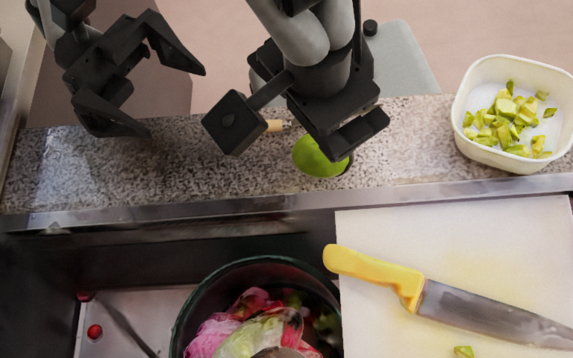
Say how far the chef knife seen at (475, 307) is from the spot at (255, 127). Answer in a sentence. From the chef knife seen at (475, 307) to the spot at (255, 127) it is 0.325m.
Say how far the spot at (493, 252) is from the spot at (269, 262). Answer in a sentence. From the spot at (493, 252) to the spot at (269, 262) it is 0.270m.
Say how far the spot at (396, 87) is from the spot at (542, 183). Answer in a sentence. From the spot at (396, 87) to the spot at (542, 183) it is 0.857m.
Say how far the spot at (424, 85) is from the spot at (332, 165). Answer in a sentence. From the spot at (424, 85) to the spot at (332, 165) it is 0.901m.
Give me the range from the camera to the spot at (493, 252). Answer in a sentence. Seen from the camera, the spot at (493, 252) lies at a depth of 0.626m.
Let me know the depth of the spot at (332, 165). Answer in a sentence. In this image, the depth of the spot at (332, 165) is roughly 0.637m.
quick q: the spot at (255, 127) under 0.6m from the cam? (yes/no) yes
Depth-wise, the spot at (269, 262) or the chef knife seen at (475, 307): which comes first? Answer in a sentence. In the depth comparison of the spot at (269, 262) and the chef knife seen at (475, 307), the closer one is the chef knife seen at (475, 307).
